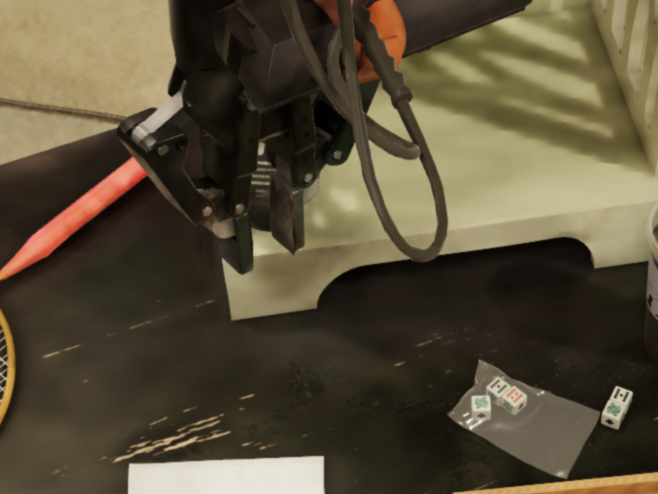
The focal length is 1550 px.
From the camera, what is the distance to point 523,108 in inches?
56.97

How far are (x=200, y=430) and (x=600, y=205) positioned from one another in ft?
1.323

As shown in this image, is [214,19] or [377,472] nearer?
[214,19]

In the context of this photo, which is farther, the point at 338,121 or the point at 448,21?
the point at 338,121

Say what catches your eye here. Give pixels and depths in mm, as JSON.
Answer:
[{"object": "wooden tray wall", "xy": [557, 489], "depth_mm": 1257}, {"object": "clear packet", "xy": [507, 406], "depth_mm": 1322}, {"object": "racket", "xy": [31, 249], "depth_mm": 1450}]

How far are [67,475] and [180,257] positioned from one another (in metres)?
0.252

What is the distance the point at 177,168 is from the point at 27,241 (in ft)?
2.626

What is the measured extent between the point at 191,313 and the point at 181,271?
5.1 centimetres

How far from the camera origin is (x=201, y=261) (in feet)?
4.785

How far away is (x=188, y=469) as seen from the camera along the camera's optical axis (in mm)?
1311

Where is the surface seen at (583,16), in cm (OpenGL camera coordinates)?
(24.9, 22.5, -152.2)

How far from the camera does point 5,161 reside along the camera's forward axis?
6.803 ft

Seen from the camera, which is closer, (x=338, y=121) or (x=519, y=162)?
(x=338, y=121)

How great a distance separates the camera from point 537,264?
4.723ft

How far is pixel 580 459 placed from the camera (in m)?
1.303

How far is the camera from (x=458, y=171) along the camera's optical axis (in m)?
1.400

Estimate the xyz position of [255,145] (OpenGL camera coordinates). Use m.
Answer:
(-0.033, 0.046, -0.706)

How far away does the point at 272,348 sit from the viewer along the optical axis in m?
1.390
